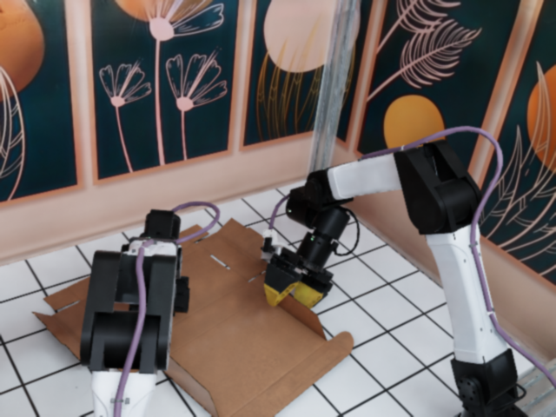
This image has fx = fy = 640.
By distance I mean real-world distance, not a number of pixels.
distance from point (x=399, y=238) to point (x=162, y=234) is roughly 0.69 metres
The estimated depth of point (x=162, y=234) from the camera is 0.99 metres.
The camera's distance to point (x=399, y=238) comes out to 1.50 metres.
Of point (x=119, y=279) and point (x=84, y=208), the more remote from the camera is point (x=84, y=208).
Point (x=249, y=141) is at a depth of 1.49 metres.
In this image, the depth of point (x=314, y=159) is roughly 1.64 metres.
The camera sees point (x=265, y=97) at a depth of 1.45 metres.
